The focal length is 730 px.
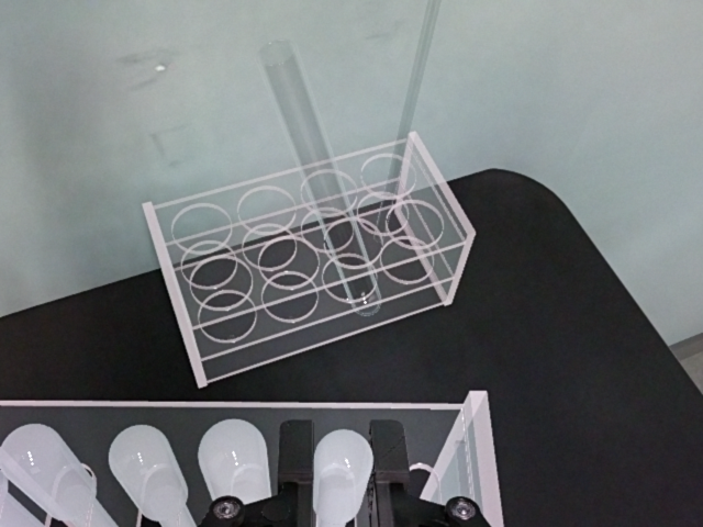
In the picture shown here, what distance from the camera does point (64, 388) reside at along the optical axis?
400mm

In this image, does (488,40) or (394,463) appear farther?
(488,40)

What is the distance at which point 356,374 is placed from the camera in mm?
414

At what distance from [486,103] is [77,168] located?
0.772ft

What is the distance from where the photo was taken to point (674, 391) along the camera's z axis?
16.57 inches

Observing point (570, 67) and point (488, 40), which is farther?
point (570, 67)

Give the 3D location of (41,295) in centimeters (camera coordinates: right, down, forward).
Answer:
(-17.8, 1.9, 42.0)

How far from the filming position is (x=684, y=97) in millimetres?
532

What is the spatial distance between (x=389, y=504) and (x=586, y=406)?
0.934ft

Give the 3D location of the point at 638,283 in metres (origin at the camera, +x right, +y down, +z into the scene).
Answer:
(0.334, 0.024, 0.855)

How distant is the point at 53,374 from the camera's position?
0.40 meters

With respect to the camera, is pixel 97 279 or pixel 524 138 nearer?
pixel 97 279

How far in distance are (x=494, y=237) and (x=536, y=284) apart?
41 millimetres

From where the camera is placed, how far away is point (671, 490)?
1.278 ft

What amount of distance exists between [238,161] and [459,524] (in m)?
0.28

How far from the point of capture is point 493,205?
1.596ft

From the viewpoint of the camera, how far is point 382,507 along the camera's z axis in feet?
0.51
